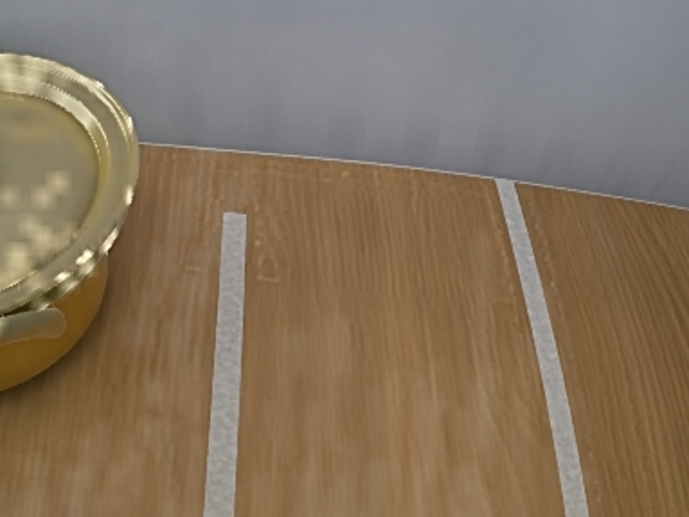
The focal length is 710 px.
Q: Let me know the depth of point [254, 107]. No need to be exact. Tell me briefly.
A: 38 centimetres or so.
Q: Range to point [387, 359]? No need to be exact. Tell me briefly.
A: It's about 33 centimetres away.
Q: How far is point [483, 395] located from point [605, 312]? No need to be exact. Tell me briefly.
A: It comes to 10 centimetres.
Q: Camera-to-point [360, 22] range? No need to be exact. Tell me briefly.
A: The camera is 34 centimetres from point [360, 22].
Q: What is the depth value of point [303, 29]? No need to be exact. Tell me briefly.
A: Roughly 34 centimetres from the viewpoint.
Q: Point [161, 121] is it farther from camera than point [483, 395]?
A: Yes
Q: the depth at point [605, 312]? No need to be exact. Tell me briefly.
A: 38 centimetres from the camera.
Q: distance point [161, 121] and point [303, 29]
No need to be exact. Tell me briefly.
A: Best guess: 10 centimetres.
